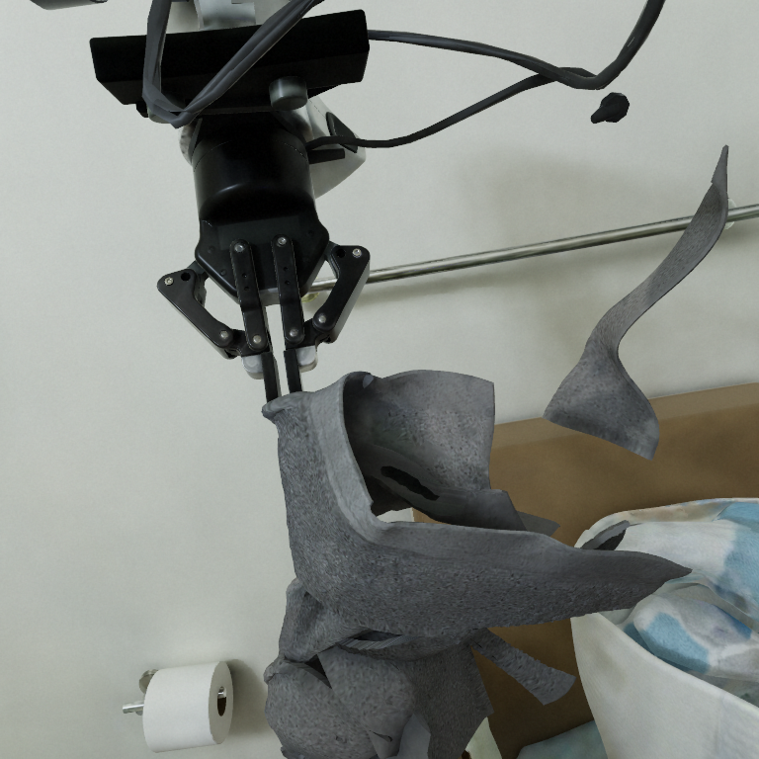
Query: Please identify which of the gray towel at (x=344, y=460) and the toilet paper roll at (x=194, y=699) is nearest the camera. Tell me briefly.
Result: That would be the gray towel.
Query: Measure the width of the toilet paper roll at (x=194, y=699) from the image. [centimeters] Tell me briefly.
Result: Looks like 14.9cm.
